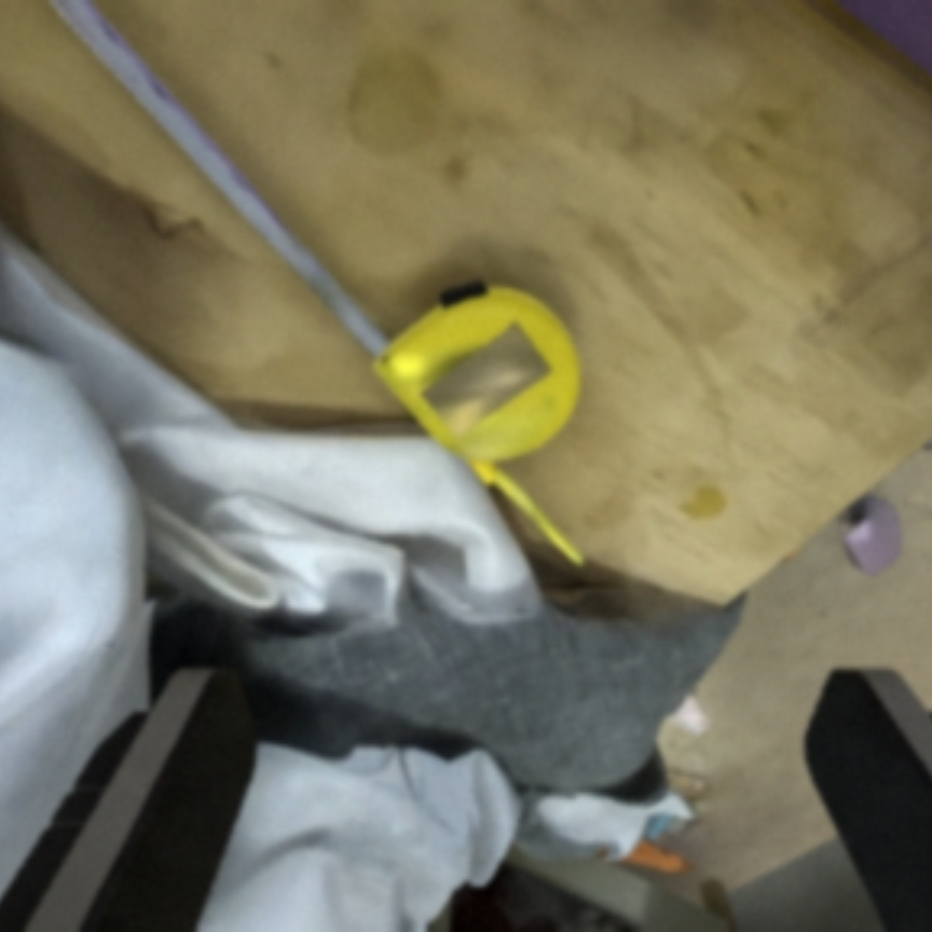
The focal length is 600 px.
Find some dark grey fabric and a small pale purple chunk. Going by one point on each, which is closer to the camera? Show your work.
Dark grey fabric: at (580, 694), depth ≈ 26.3 cm
Small pale purple chunk: at (878, 545), depth ≈ 107.3 cm
Comparison: 26.3 < 107.3
Closer to the camera: dark grey fabric
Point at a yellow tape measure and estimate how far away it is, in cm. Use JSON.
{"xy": [487, 354], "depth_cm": 19.3}
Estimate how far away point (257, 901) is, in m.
0.186
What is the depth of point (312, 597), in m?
0.231
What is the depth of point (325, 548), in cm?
23.0
